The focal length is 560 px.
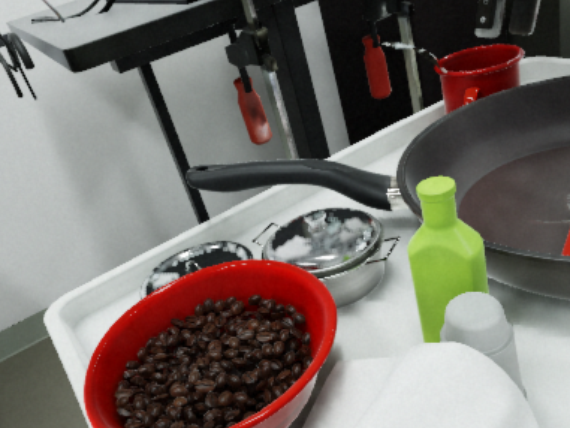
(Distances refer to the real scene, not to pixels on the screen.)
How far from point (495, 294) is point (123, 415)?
262 mm

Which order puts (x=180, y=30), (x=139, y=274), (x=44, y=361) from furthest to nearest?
(x=44, y=361) → (x=180, y=30) → (x=139, y=274)

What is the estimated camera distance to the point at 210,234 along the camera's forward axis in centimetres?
55.0

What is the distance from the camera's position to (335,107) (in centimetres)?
216.6

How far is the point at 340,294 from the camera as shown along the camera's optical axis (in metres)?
0.42

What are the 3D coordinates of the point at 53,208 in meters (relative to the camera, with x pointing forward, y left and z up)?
(1.761, 0.718, 0.015)

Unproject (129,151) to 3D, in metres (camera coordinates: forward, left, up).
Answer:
(1.826, 0.499, 0.199)

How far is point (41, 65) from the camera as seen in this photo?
1.63 metres

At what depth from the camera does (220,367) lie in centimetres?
36.5

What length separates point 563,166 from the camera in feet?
1.67

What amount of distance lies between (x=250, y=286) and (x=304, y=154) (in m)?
0.46

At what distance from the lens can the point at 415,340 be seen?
0.38 meters

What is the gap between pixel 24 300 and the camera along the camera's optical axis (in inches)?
70.89

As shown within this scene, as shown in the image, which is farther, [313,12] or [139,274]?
[313,12]

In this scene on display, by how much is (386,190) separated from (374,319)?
0.392 feet

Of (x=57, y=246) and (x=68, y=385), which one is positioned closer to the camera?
(x=68, y=385)

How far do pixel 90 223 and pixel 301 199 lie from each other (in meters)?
1.40
